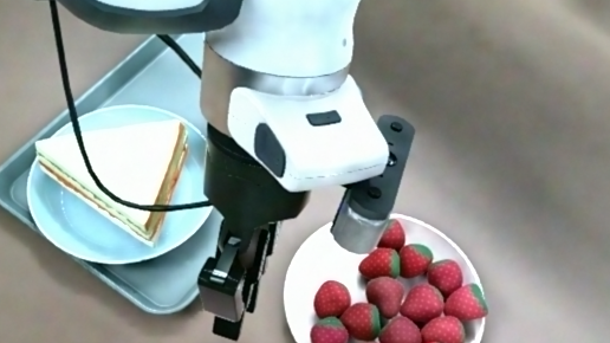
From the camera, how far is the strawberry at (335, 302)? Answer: 62.6 cm from the camera.
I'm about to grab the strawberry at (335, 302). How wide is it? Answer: 3.4 cm, roughly.
